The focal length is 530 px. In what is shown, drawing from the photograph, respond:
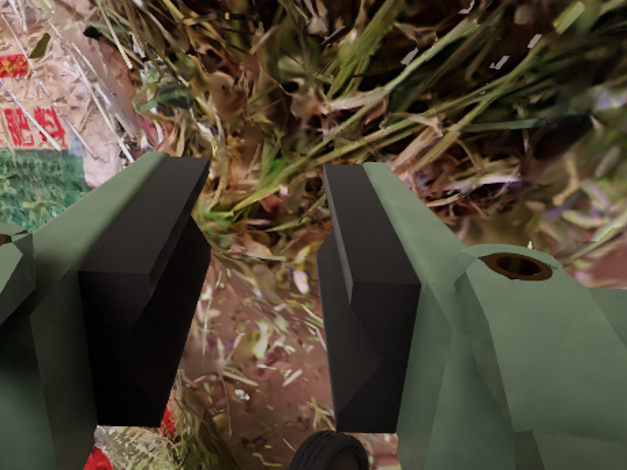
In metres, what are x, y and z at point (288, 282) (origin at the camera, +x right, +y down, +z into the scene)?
(-0.028, 0.053, 0.586)

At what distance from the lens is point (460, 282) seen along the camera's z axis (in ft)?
0.16

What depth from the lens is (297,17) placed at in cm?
38.2

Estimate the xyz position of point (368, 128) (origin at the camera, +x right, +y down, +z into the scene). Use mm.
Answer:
(43, -83, 422)

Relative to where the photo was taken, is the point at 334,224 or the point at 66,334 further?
the point at 334,224

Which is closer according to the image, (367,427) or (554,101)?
(367,427)

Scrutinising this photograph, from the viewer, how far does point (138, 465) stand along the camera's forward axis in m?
0.97

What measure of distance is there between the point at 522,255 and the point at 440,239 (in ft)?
0.05

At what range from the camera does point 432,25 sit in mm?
359

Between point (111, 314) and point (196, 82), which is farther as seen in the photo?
point (196, 82)

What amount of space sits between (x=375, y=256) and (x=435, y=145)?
15.31 inches

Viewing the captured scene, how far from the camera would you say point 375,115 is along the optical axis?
16.53 inches

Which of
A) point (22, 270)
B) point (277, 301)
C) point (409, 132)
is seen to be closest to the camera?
point (22, 270)

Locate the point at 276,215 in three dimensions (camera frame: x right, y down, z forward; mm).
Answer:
(-36, -18, 510)

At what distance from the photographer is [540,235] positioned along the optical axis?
1.564 ft

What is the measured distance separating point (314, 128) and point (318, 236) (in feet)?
0.42

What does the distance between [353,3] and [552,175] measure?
0.20 meters

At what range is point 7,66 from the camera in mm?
800

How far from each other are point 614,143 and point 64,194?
78.1 centimetres

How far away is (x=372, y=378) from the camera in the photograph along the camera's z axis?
0.204ft

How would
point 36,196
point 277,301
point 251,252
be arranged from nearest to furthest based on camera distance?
point 251,252 < point 277,301 < point 36,196

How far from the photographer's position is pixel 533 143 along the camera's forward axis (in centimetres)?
42.8
